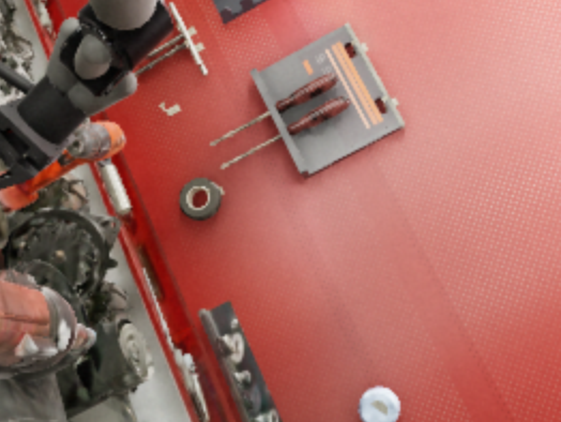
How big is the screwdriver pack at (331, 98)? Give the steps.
True size ~ 16.8 cm
Edge pixels: (276, 126), (378, 75)
Size in pixels = sqrt((378 - 276)**2 + (126 - 75)**2) = 114 px
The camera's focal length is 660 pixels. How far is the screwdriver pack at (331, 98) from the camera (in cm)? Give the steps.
Depth = focal length * true size / size in pixels = 660 * 16.8 / 114 = 97.3 cm
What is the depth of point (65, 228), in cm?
83.0
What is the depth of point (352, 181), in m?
0.963
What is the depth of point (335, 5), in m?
1.019
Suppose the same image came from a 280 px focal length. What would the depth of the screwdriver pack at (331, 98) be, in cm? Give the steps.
Depth = focal length * true size / size in pixels = 280 * 16.8 / 114 = 41.3 cm
